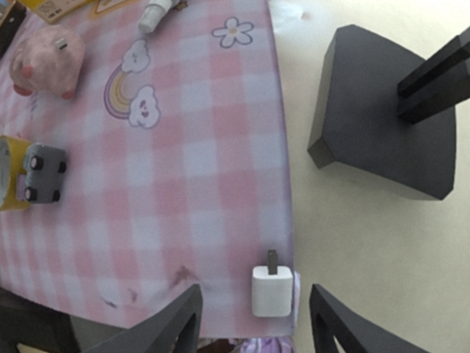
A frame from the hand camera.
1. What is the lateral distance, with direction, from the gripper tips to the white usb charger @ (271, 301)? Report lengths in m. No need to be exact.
0.01 to the right
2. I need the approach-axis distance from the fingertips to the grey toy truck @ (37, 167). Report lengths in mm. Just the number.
44
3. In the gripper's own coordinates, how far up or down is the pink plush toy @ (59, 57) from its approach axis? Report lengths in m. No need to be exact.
0.16 up
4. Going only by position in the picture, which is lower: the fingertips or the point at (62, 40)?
The fingertips
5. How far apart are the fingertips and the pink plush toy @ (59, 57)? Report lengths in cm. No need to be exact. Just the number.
24
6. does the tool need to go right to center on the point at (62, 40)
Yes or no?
No
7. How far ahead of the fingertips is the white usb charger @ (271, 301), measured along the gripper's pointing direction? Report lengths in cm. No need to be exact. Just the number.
2
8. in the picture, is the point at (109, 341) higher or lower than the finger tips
Lower
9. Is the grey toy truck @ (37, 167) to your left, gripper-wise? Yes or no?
Yes
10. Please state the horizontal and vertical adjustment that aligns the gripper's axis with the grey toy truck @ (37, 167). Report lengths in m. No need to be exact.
0.18 to the left; 0.06 up
